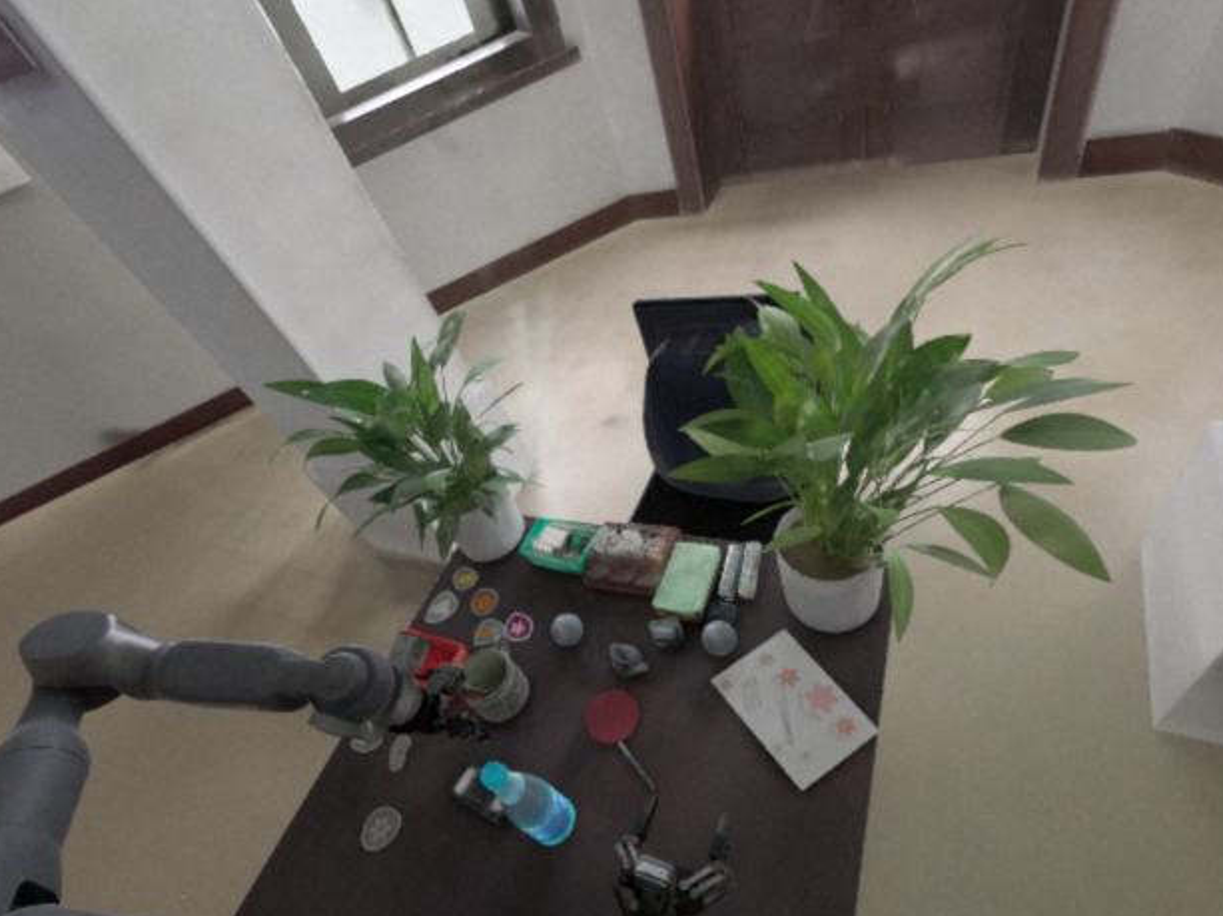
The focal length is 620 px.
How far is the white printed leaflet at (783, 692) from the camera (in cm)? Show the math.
Real size: about 20.5 cm
Edge pixels: (750, 652), (839, 760)
Size in pixels = sqrt((839 - 750)^2 + (760 - 652)^2) = 140 px
Depth = focal length * real size / size in pixels = 620 * 20.5 / 140 = 90.8 cm
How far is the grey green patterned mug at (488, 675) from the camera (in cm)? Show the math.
Real size: about 12.4 cm
Edge pixels: (477, 652), (509, 718)
Size in pixels = sqrt((509 - 477)^2 + (718 - 652)^2) = 73 px
Depth = focal length * real size / size in pixels = 620 * 12.4 / 73 = 105.3 cm
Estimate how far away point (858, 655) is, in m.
0.962
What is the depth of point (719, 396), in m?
1.354
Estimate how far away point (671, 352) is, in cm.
140.7
